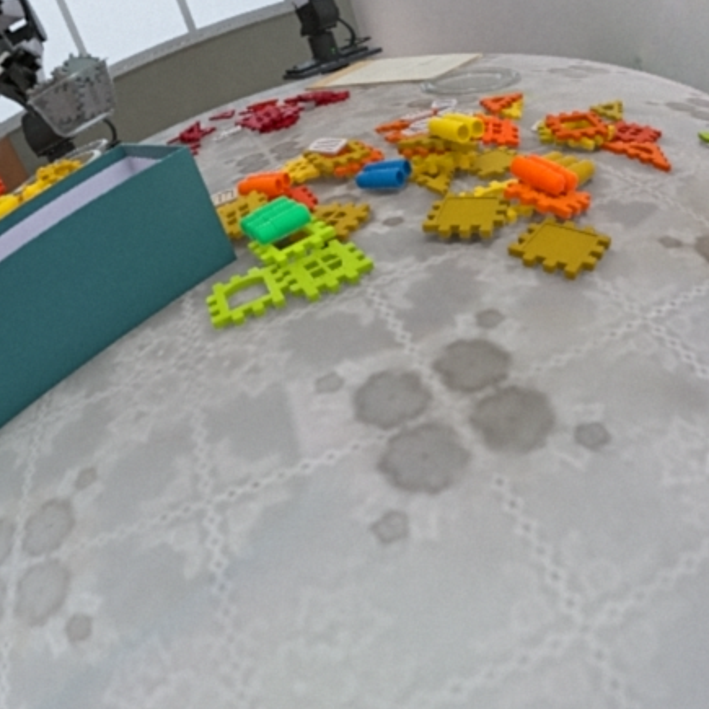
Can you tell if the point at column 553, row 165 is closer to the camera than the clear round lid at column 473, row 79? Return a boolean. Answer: True
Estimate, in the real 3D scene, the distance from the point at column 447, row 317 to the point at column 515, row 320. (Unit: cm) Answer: 3.7 cm
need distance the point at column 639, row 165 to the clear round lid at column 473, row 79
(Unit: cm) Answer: 38.6 cm
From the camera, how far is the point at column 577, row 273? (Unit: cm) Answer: 27.1 cm
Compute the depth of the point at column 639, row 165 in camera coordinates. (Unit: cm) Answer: 36.3 cm
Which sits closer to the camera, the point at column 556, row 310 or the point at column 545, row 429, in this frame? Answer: The point at column 545, row 429
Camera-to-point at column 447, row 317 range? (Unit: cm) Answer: 27.3 cm
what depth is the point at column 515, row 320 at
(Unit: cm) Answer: 25.9 cm
